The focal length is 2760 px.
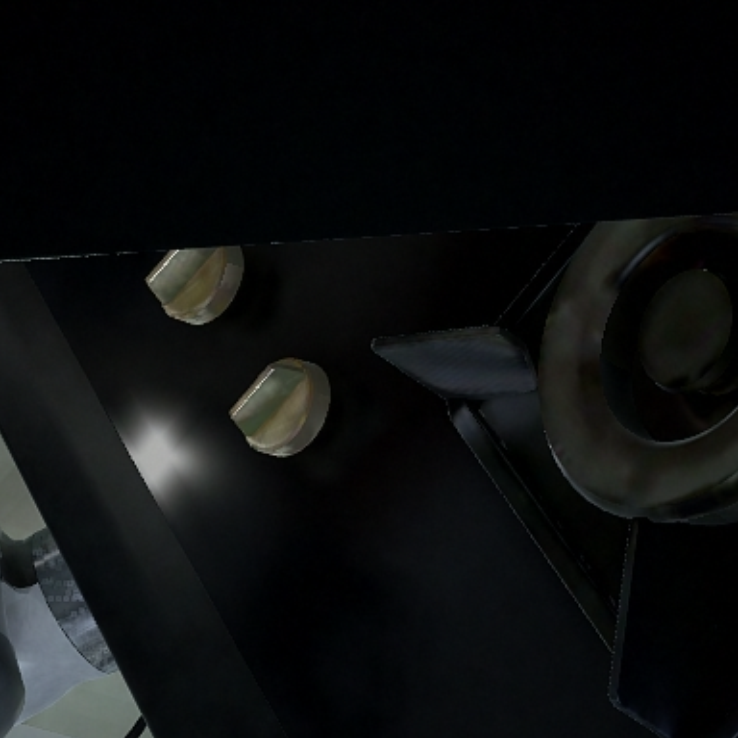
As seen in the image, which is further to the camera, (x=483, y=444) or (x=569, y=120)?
(x=483, y=444)

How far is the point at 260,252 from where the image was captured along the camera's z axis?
1213mm

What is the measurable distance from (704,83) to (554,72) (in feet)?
0.12

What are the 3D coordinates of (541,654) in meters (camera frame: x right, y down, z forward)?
(0.064, 0.107, 1.033)

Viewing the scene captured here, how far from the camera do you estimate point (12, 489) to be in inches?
66.63

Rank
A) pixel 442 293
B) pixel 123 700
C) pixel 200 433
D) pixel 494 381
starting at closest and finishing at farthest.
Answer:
pixel 494 381, pixel 442 293, pixel 200 433, pixel 123 700

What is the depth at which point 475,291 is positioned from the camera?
43.85 inches

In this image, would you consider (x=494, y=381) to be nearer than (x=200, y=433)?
Yes

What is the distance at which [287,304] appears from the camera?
1.19 metres

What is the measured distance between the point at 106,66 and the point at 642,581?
19.60 inches

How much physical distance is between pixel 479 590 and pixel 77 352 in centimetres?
29.6

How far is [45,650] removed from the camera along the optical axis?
1.47 m

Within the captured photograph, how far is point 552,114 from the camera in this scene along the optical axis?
20.58 inches

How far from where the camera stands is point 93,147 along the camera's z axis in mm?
479

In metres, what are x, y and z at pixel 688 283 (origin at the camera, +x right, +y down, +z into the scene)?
(0.112, -0.030, 0.968)

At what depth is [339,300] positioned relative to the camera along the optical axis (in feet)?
3.83

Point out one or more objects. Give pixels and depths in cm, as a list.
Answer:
- knob (293, 385): 114.3 cm
- burner grate (652, 662): 93.2 cm

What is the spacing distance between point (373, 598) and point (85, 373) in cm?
23.5
